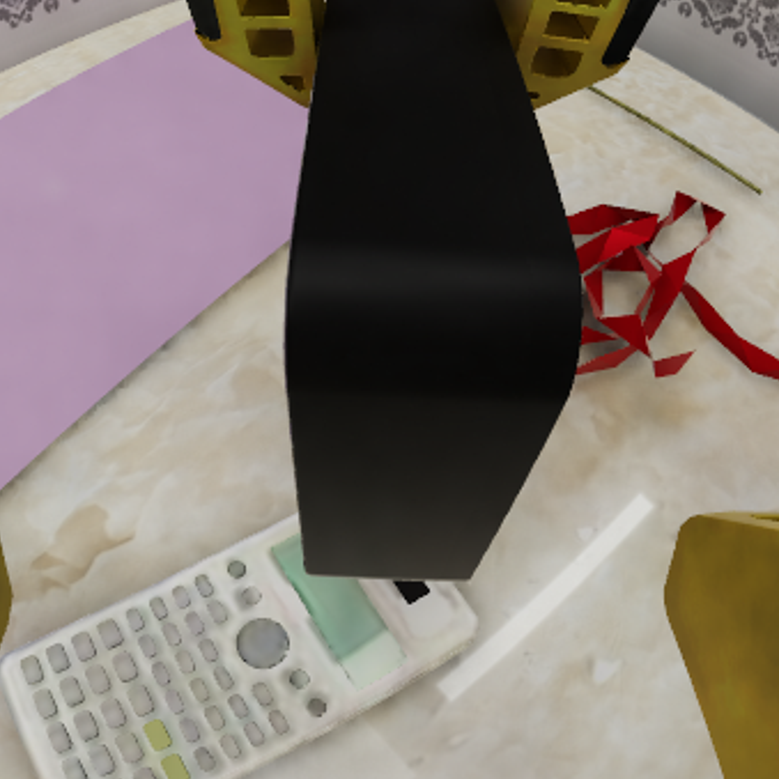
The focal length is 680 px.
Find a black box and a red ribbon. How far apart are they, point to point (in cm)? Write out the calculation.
Black box: pixel (428, 292), depth ≈ 8.9 cm
Red ribbon: pixel (614, 237), depth ≈ 35.3 cm
Gap across the image ≈ 16.4 cm
Depth gap = 35.3 - 8.9 = 26.4 cm
Straight-line distance = sqrt(gap across the image^2 + depth gap^2) = sqrt(16.4^2 + 26.4^2) = 31.1 cm
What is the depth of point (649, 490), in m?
0.276
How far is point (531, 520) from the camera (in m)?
0.270
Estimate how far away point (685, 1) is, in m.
0.497
